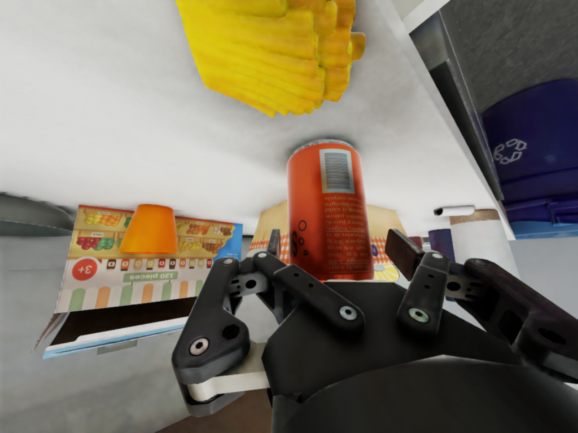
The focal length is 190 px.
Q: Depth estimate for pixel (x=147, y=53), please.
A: Maybe 3.5 inches.
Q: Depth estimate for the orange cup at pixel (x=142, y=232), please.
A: Maybe 11.5 inches.
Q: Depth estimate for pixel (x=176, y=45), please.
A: Maybe 3.4 inches.
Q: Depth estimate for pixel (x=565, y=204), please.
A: Maybe 36.0 inches.
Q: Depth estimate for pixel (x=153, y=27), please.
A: Maybe 3.1 inches.
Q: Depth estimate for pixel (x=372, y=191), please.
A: Maybe 10.8 inches.
